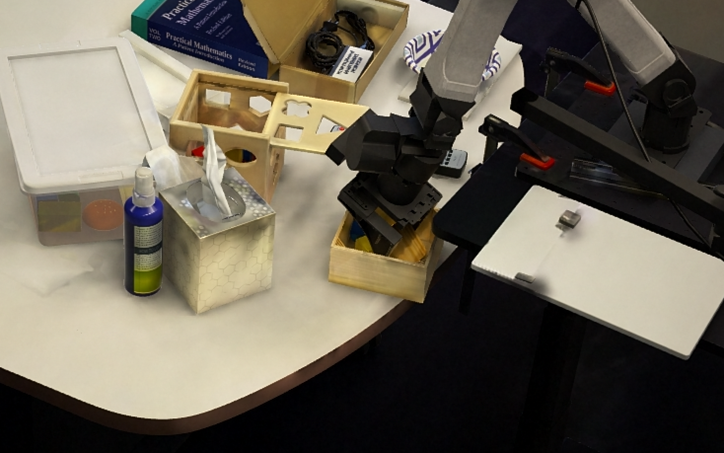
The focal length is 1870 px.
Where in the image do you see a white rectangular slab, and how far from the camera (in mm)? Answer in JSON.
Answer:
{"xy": [610, 286], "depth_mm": 2312}

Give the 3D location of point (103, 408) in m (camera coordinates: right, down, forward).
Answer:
(-0.319, 0.224, 2.300)

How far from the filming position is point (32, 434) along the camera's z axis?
329.4 cm

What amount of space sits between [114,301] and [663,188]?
898 millimetres

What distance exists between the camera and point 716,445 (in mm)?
3412

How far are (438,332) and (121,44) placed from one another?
111.8cm

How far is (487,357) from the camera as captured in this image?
354.8cm

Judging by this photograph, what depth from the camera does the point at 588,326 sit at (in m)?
3.643

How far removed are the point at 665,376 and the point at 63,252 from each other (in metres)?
1.434

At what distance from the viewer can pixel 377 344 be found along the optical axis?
3.518 metres

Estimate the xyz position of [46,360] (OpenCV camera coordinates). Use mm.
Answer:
(-398, 169, 2357)

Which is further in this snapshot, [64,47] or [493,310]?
[493,310]

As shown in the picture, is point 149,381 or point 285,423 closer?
point 149,381

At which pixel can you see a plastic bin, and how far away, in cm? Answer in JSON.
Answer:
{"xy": [77, 214], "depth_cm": 249.7}

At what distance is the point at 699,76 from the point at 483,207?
487mm

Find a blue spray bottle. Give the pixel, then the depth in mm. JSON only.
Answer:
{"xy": [150, 255], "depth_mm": 2422}

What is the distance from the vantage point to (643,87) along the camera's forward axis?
2398 mm

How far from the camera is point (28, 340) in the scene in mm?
2383

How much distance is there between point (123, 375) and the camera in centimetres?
234.8

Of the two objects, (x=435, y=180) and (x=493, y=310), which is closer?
(x=435, y=180)
